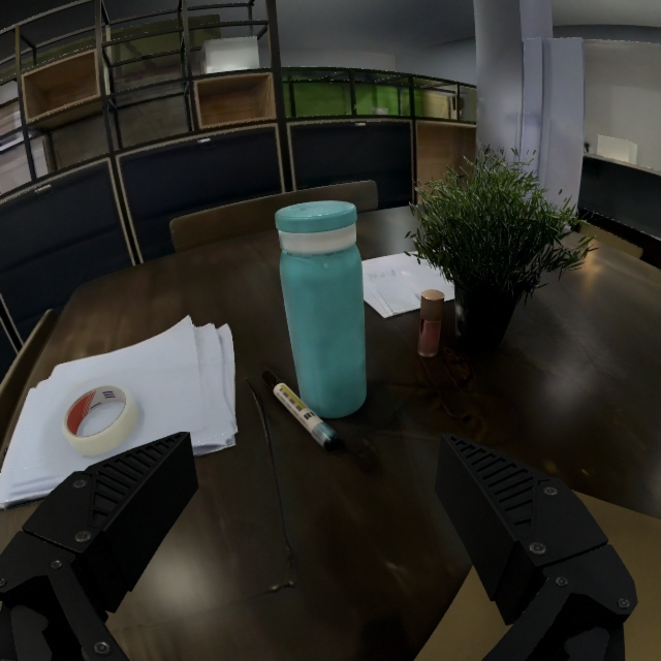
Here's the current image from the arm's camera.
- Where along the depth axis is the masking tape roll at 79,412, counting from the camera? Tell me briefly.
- Around 32.3 centimetres.
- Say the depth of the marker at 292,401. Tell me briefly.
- 33.5 centimetres or so.
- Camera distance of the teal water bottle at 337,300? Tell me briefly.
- 26.4 centimetres.
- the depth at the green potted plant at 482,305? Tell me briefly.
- I'd estimate 36.3 centimetres.
